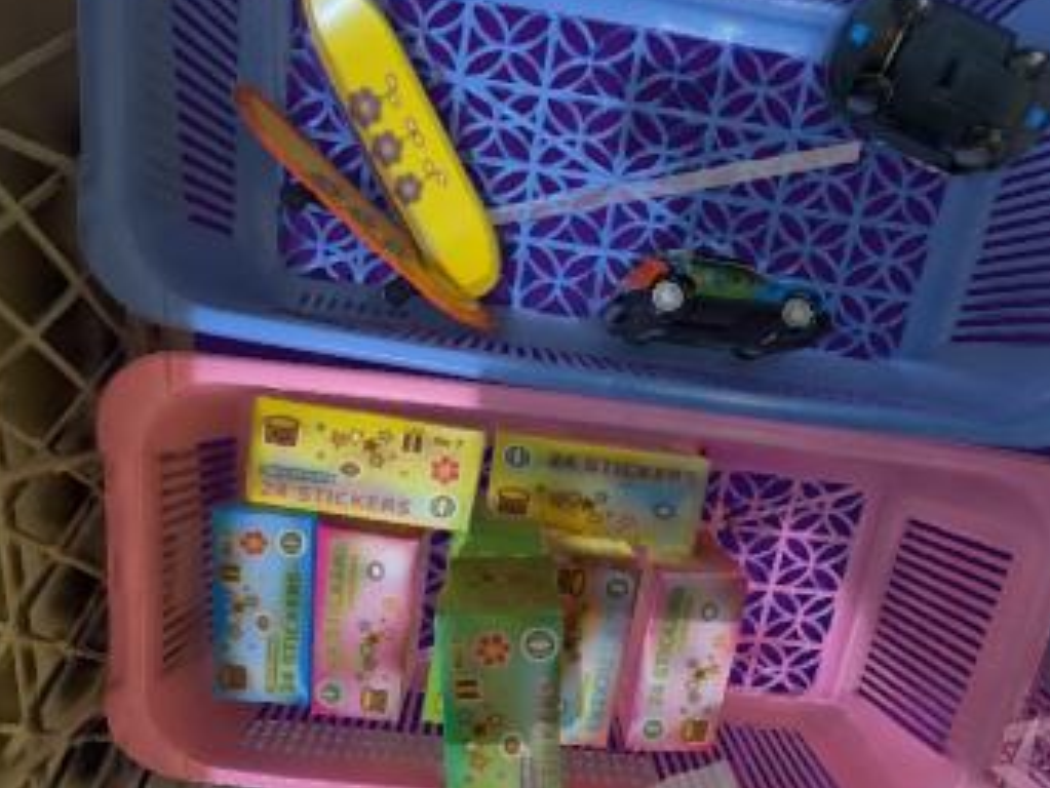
- The yellow sticker box at column 645, row 487 width in centimetres?
= 3.3
- What is the real-world size of the yellow sticker box at column 645, row 487 at its longest in centimetres?
= 6.4
- For this photo, is the green sticker box at column 491, row 777 or the pink sticker box at column 346, row 620 closer to the camera?
= green sticker box
- For a two-finger grasp, how wide is the toy car at column 663, row 300 in centimetres?
= 3.2
